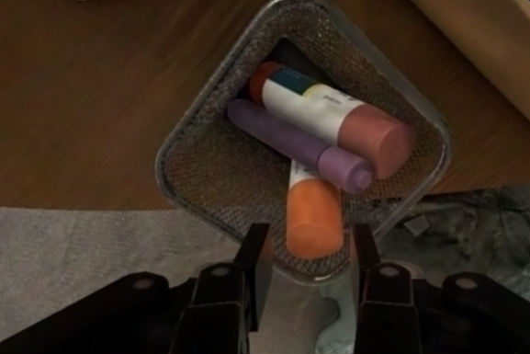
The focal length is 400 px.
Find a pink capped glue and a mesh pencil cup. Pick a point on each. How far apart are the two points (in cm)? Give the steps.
Pink capped glue: at (302, 96), depth ≈ 20.3 cm
Mesh pencil cup: at (253, 32), depth ≈ 13.8 cm
Difference in the image plane ≈ 1.4 cm
Depth difference = 20.3 - 13.8 = 6.5 cm
Straight-line distance = √(difference in the image plane² + depth difference²) = √(1.4² + 6.5²) = 6.6 cm
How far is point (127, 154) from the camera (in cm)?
25.7
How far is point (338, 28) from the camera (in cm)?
14.2
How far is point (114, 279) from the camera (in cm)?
78.7
